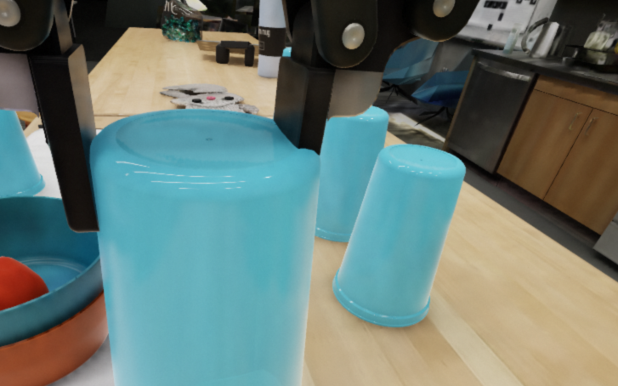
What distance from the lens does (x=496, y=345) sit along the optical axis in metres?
0.28

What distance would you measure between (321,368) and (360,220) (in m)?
0.10

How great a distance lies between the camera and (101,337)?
21.0cm

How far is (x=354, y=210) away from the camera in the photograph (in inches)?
14.40

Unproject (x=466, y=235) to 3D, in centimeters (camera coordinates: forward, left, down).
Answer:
(41.8, -15.8, 4.9)

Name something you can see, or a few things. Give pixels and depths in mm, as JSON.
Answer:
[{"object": "gray crocheted animal", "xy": [223, 99], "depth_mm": 785}, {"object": "blue cup", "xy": [389, 208], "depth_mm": 252}]

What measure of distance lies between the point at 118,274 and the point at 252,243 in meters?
0.03

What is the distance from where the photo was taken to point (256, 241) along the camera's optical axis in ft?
0.26

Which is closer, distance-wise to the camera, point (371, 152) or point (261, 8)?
point (371, 152)

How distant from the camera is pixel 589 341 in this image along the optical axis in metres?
0.30

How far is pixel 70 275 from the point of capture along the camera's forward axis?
0.24 m

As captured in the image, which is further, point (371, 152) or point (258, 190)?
point (371, 152)

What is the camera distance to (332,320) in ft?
0.90

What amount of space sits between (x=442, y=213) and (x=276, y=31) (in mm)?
893

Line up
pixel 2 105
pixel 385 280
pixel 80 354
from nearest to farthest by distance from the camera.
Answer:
pixel 2 105 → pixel 80 354 → pixel 385 280

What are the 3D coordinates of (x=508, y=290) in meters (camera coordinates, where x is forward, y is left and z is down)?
(0.340, -0.165, 0.086)

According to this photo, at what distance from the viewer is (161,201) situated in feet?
0.23

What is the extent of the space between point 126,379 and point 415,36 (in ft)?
0.37
